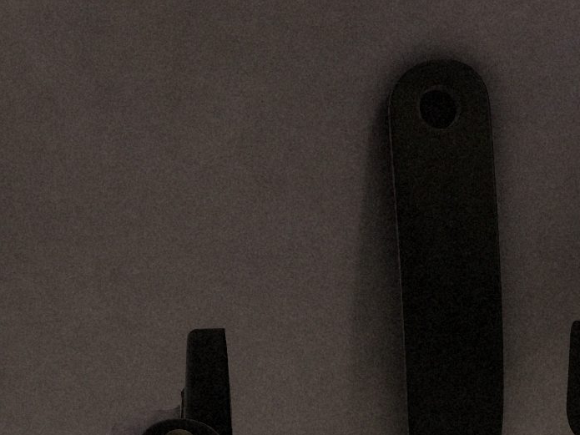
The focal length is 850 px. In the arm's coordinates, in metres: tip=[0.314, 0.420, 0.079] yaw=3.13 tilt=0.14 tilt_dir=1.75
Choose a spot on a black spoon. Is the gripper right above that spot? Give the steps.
Black spoon: pixel (455, 243)
Spot straight below the gripper: (321, 197)
Error right in the picture: about 0.032 m
Error up in the picture: about -0.006 m
Picture right, in the arm's axes = (cos(yaw), sin(yaw)) = (cos(3.13), sin(3.13)) = (-1.000, 0.012)
Picture up, in the arm's axes = (-sin(yaw), cos(yaw)) = (-0.012, -1.000)
Move = error right * picture right + error up * picture up = 0.032 * (-1.000, 0.012) + (-0.006) * (-0.012, -1.000) = (-0.032, 0.006) m
New position = tip + move = (0.314, 0.420) + (-0.032, 0.006) = (0.282, 0.426) m
Length of the move = sqrt((-0.032)^2 + 0.006^2) = 0.033 m
Lined up (within 0.02 m)? 0.033 >= 0.02, so no
